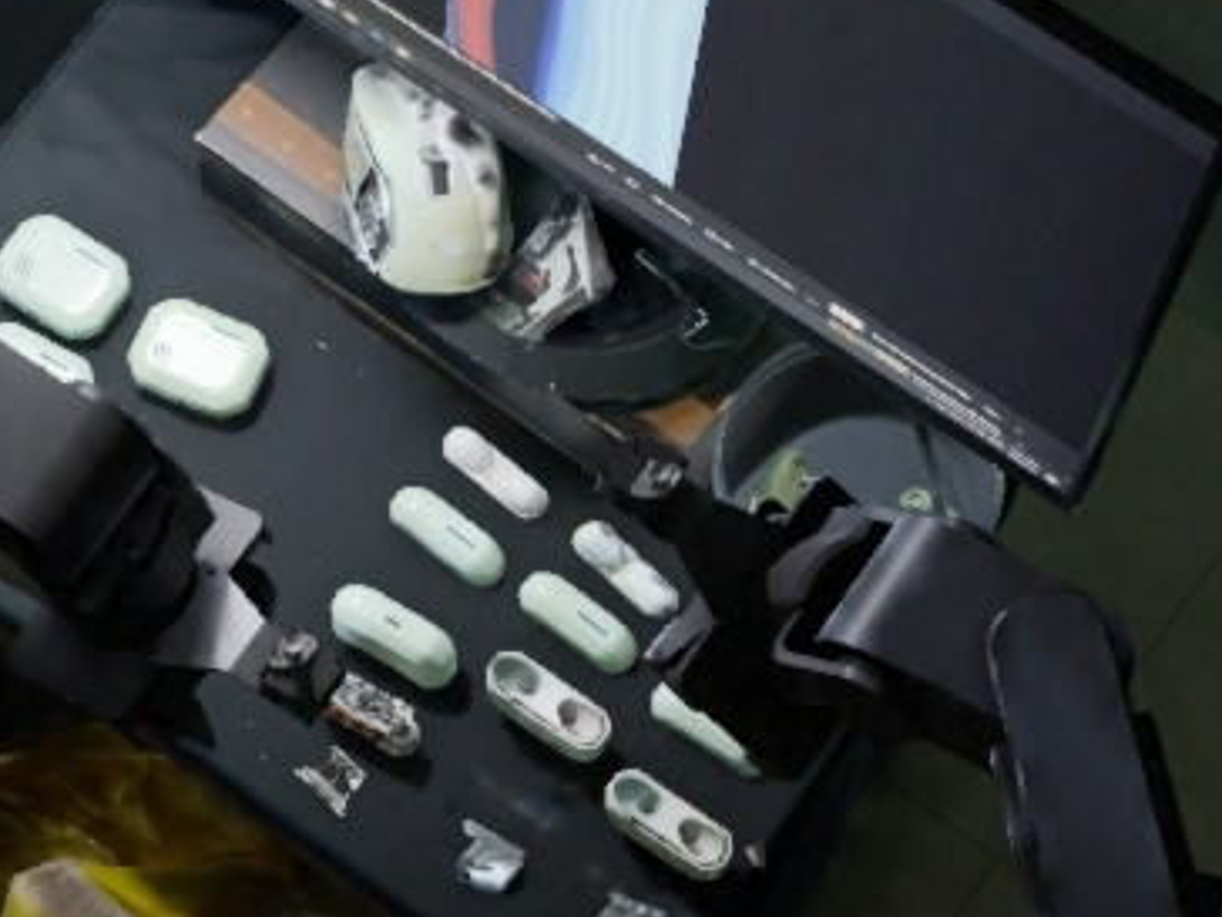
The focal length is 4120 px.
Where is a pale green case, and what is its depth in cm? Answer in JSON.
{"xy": [58, 270], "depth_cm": 187.8}
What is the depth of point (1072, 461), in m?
1.653
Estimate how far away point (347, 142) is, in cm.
181.3
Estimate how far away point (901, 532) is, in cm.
147.8
